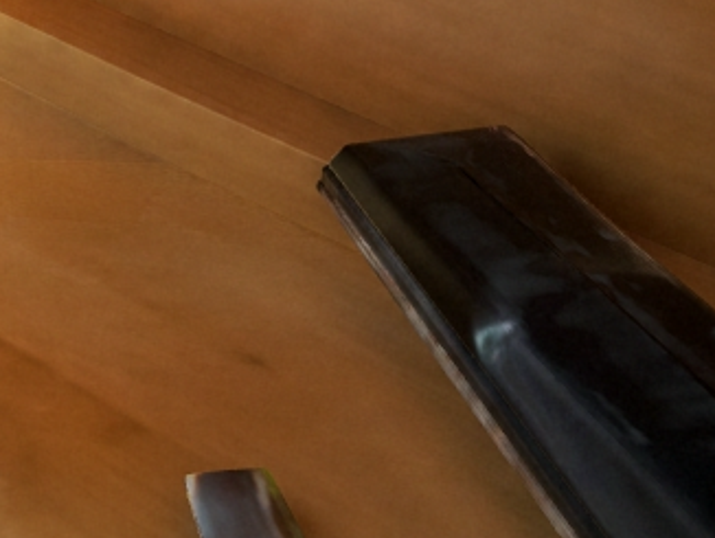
[INFO] the spot at (487, 271) depth estimate (inches): 12.2
[INFO] the black block at (672, 523) depth estimate (inches): 9.4
[INFO] the spot at (420, 301) depth estimate (inches): 12.7
